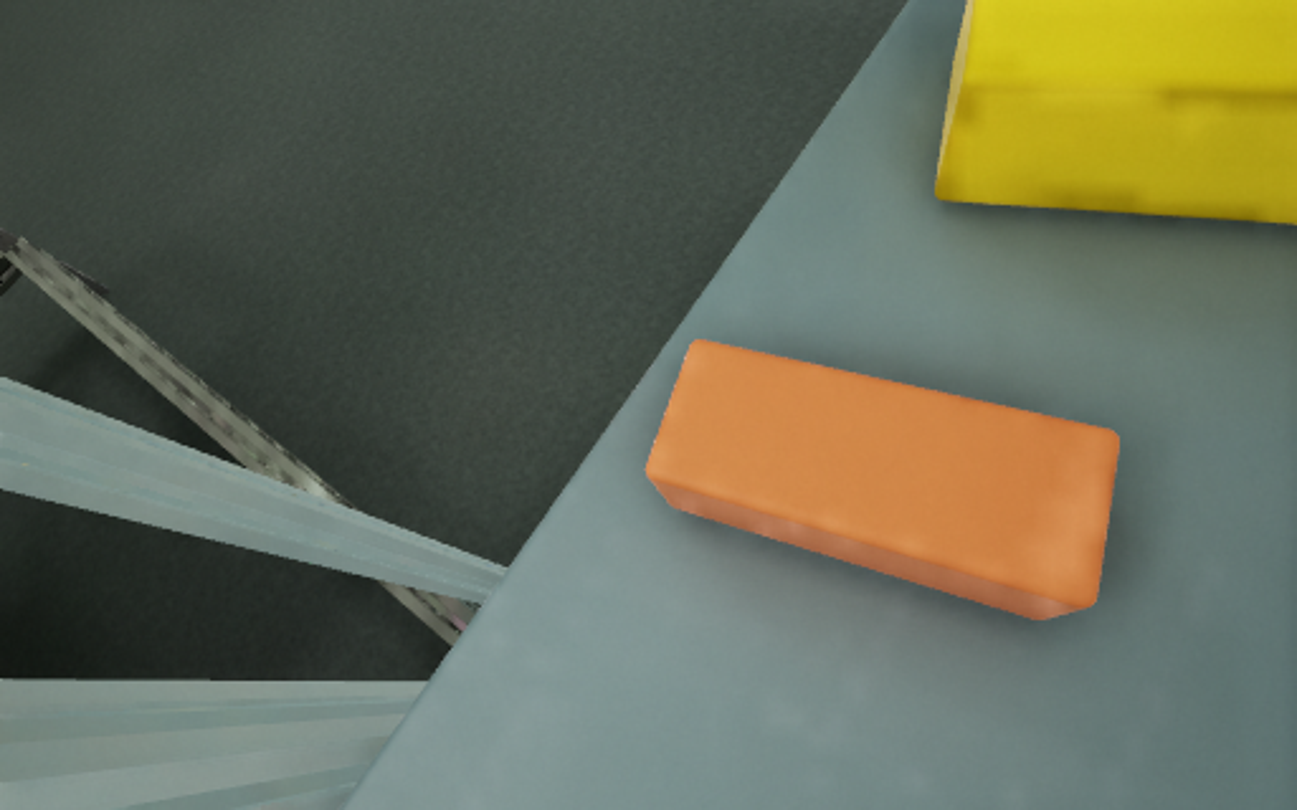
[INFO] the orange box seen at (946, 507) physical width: 0.047 m
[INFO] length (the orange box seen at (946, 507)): 0.098 m
